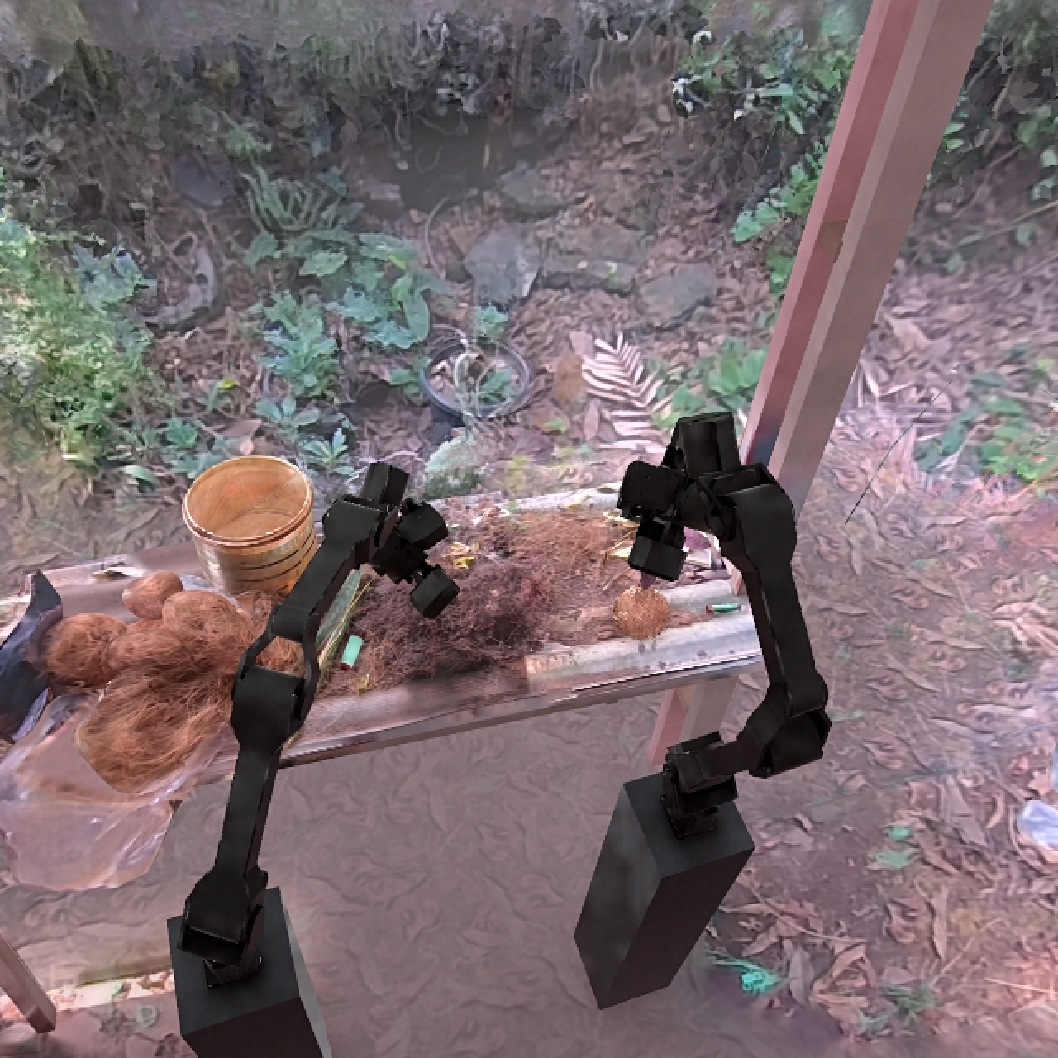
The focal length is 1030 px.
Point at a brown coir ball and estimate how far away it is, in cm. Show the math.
Pixel: (647, 614)
Endpoints: (630, 588), (653, 637)
Size in the image = √((653 − 630)² + (637 − 588)²) = 54 px
True size ≈ 8.2 cm
Depth = focal length × true size / size in the image = 1030 × 8.2 / 54 = 156.4 cm
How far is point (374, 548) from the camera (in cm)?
129.8
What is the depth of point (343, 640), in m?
1.54
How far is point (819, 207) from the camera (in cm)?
122.5
